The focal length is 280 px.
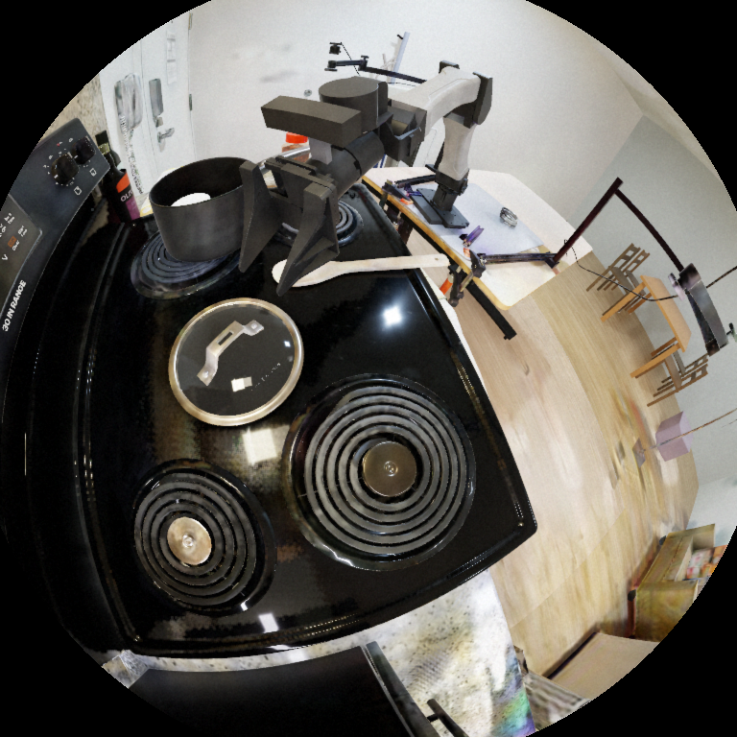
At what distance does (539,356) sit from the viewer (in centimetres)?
170.5

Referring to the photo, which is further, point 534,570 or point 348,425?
point 534,570

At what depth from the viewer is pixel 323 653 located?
0.21 meters

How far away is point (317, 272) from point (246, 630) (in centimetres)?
48.1

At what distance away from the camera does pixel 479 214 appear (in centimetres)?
77.0

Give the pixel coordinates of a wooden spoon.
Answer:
(364, 266)

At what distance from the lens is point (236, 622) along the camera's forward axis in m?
0.18

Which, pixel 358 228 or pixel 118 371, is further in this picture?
pixel 358 228

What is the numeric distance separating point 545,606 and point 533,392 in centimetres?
137.3

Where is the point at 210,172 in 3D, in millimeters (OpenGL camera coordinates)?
(-280, 348, -346)

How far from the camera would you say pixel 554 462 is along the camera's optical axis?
4.459ft

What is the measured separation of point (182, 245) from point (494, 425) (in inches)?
20.11

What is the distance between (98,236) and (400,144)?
539mm

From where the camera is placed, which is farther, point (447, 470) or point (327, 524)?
point (447, 470)

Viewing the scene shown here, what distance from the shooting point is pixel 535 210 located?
978 mm

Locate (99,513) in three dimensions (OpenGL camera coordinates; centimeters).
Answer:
(-32.7, -17.7, -18.5)

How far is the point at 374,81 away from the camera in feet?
0.54

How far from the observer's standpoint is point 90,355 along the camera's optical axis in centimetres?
25.8
